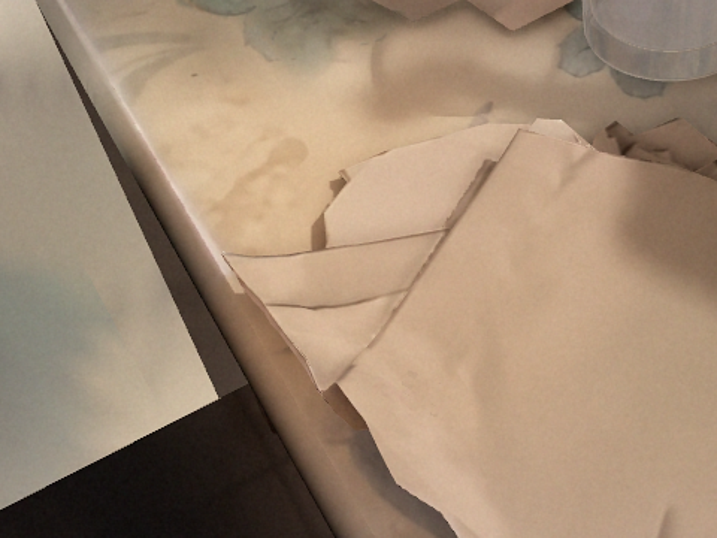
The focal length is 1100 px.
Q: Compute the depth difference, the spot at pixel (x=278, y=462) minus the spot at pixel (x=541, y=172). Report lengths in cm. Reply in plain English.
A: 90.4 centimetres behind.
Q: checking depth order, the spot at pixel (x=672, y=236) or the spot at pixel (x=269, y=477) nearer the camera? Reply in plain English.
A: Closer: the spot at pixel (x=672, y=236)
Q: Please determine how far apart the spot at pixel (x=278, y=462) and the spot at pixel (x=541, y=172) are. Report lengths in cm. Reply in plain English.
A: 96.0 centimetres
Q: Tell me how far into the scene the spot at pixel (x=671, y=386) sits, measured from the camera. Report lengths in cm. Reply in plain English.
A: About 36.6 centimetres.
